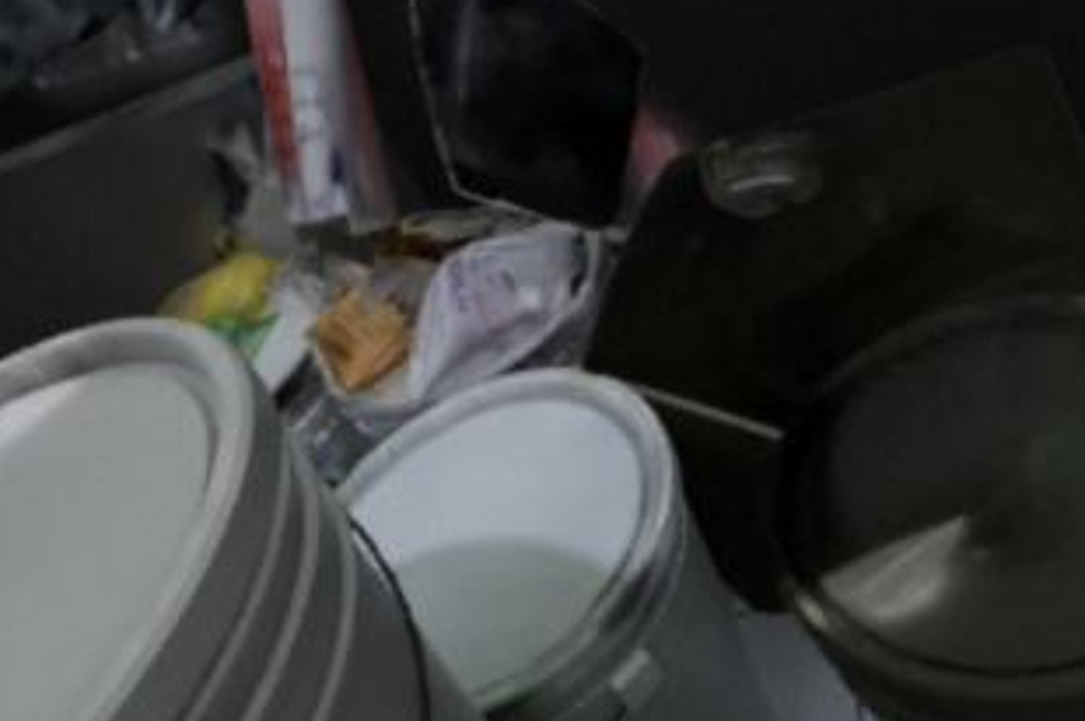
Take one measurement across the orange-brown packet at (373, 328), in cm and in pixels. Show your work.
Physical size ≈ 13.4 cm
Opposite edges: (325, 370), (430, 280)
Apparent size = sqrt((430 - 325)^2 + (370 - 280)^2) = 138 px
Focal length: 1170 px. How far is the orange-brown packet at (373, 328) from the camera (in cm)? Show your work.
Distance = focal length * physical size / apparent size = 1170 * 13.4 / 138 = 113.6 cm
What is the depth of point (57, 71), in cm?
141.1
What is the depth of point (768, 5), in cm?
121.5
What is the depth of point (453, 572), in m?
0.840
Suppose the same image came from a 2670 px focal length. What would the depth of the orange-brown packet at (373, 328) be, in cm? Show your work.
Distance = focal length * physical size / apparent size = 2670 * 13.4 / 138 = 259.3 cm
